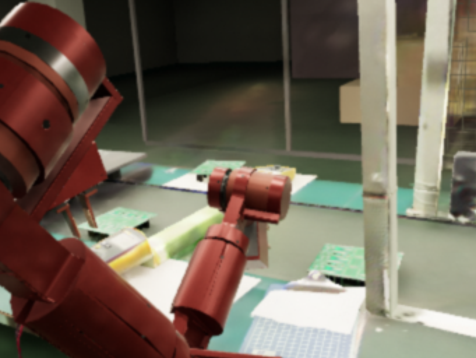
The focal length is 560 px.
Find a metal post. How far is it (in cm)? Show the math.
Pixel: (381, 101)
Opposite edges: (360, 77), (396, 77)
Apparent size = 396 - 360 = 36 px
Actual size ≈ 5.4 cm
Distance from the camera = focal length × actual size / apparent size = 560 × 5.4 / 36 = 84.0 cm
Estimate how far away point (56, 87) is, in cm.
38.2
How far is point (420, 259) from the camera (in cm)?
108.6
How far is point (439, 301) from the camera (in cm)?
93.3
